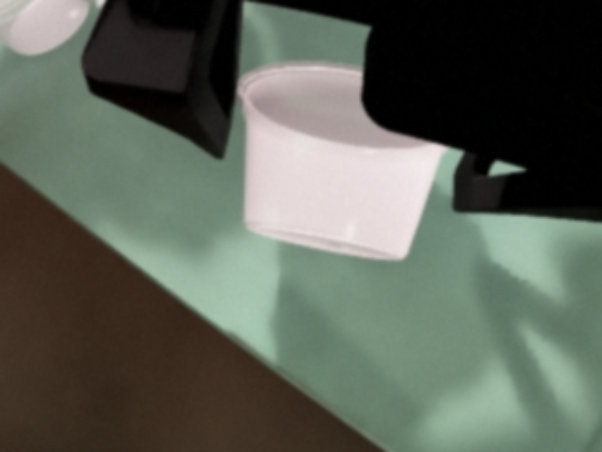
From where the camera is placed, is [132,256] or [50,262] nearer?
[132,256]

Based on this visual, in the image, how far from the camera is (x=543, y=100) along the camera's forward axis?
0.08 metres

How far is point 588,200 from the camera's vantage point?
102 mm

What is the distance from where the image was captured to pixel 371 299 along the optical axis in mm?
187

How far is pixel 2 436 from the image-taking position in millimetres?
735

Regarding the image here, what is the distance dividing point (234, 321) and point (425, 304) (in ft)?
0.22

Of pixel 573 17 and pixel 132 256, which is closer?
pixel 573 17

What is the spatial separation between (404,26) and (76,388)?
815 millimetres

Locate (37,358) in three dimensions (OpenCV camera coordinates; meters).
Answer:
(-0.412, 0.209, 0.777)

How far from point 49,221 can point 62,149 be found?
2.339 feet

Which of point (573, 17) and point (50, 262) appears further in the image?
point (50, 262)

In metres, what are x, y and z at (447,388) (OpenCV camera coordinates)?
(0.050, 0.053, 0.174)

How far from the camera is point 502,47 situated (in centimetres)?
6.9

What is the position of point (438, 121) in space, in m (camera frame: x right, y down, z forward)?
(0.022, -0.017, 0.086)

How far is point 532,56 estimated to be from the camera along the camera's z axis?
69 millimetres

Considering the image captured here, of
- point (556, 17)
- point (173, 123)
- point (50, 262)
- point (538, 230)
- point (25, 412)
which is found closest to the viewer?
point (556, 17)

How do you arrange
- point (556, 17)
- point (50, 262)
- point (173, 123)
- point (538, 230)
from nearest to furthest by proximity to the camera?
point (556, 17) < point (173, 123) < point (538, 230) < point (50, 262)

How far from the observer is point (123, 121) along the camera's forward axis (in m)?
0.23

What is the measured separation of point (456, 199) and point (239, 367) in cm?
62.2

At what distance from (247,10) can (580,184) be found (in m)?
0.19

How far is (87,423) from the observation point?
0.73 metres

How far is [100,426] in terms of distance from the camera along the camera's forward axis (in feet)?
2.39

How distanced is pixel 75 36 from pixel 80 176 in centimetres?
8.5
